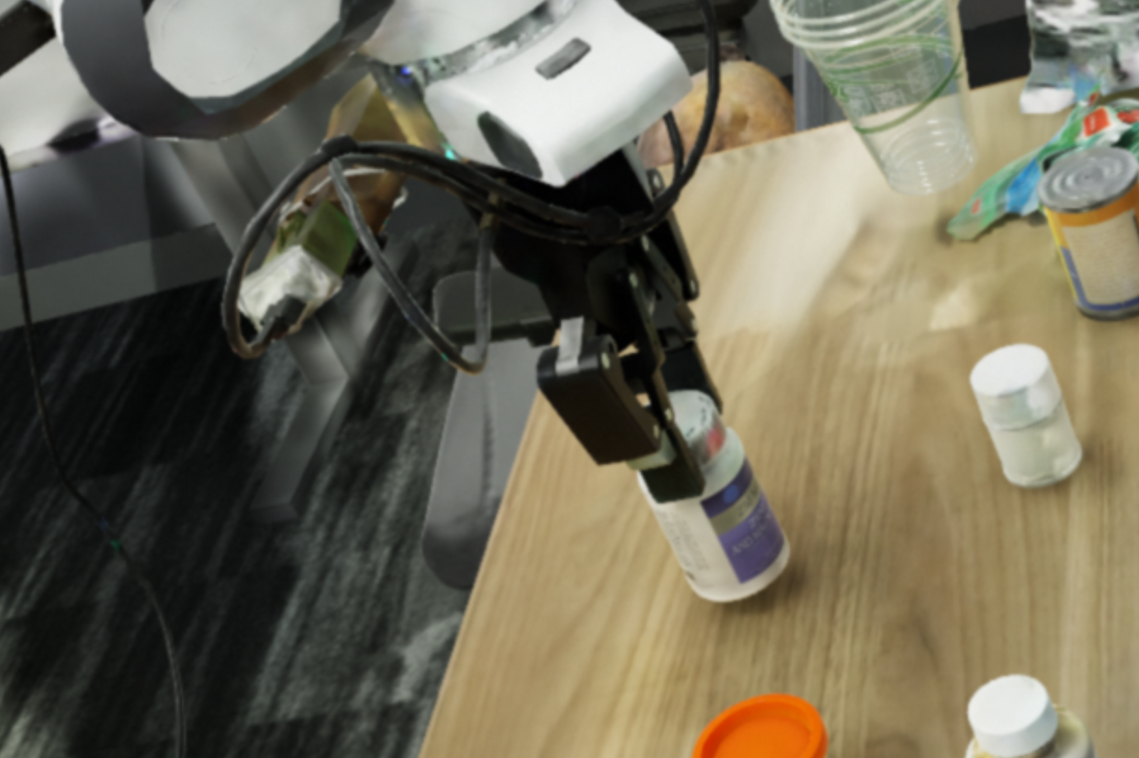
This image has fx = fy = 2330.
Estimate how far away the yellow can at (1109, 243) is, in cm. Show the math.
Actual size ≈ 7.9 cm
Edges: (1079, 152), (1134, 317)
Size in the image = sqrt((1134 - 1079)^2 + (317 - 152)^2) = 174 px
Depth = focal length * actual size / size in the image = 2330 * 7.9 / 174 = 105.8 cm
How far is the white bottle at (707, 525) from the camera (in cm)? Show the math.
Actual size ≈ 4.5 cm
Edges: (670, 545), (766, 496)
Size in the image = sqrt((766 - 670)^2 + (545 - 496)^2) = 108 px
Depth = focal length * actual size / size in the image = 2330 * 4.5 / 108 = 97.1 cm
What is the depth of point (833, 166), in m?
1.27
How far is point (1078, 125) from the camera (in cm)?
110.9
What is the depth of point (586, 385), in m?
0.87
